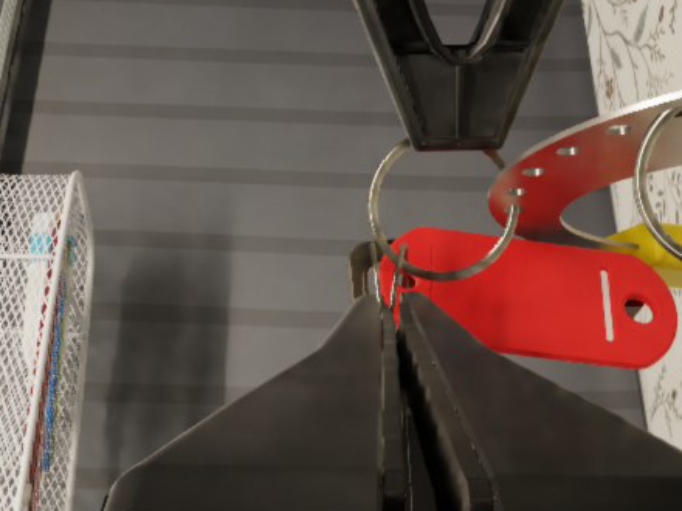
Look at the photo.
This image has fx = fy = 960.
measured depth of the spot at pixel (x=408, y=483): 127 millimetres.
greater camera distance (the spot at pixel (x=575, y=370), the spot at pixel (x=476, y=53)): The spot at pixel (x=575, y=370).
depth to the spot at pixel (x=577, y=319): 154 millimetres.
